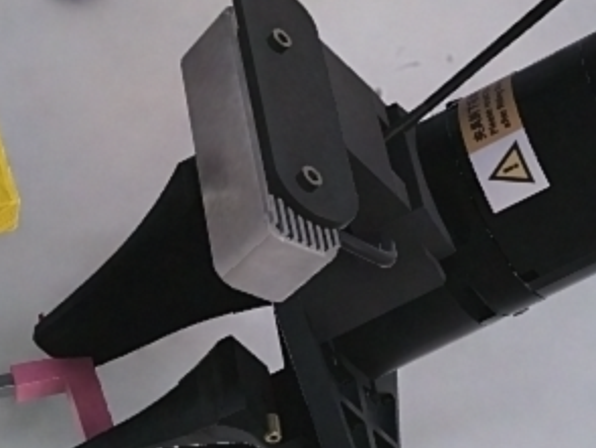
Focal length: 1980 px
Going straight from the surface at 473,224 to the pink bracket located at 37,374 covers 15.0 centimeters.
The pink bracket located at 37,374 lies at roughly 58.0 centimeters from the camera.
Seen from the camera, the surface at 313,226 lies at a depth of 45.1 centimeters.
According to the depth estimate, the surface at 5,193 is 49.9 centimeters from the camera.
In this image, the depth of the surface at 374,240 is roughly 50.1 centimeters.
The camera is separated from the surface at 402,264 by 50.2 centimeters.
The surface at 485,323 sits 52.5 centimeters from the camera.
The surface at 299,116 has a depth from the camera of 46.8 centimeters.
